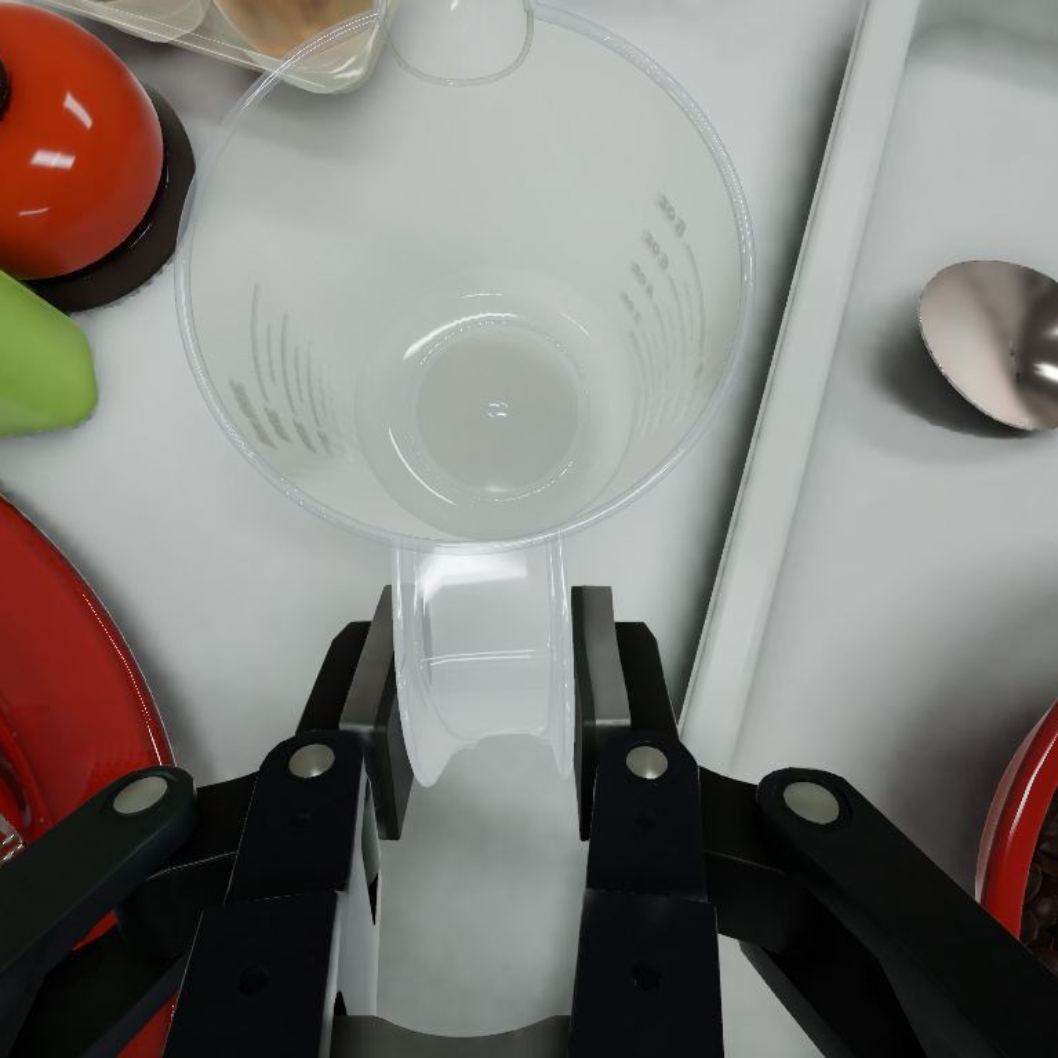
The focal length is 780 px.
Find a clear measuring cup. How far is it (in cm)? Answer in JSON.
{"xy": [493, 288], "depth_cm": 19.4}
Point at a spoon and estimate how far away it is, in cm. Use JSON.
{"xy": [1004, 320], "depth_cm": 19.8}
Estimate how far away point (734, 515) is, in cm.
17.7
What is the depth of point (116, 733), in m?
0.175
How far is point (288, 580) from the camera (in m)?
0.201
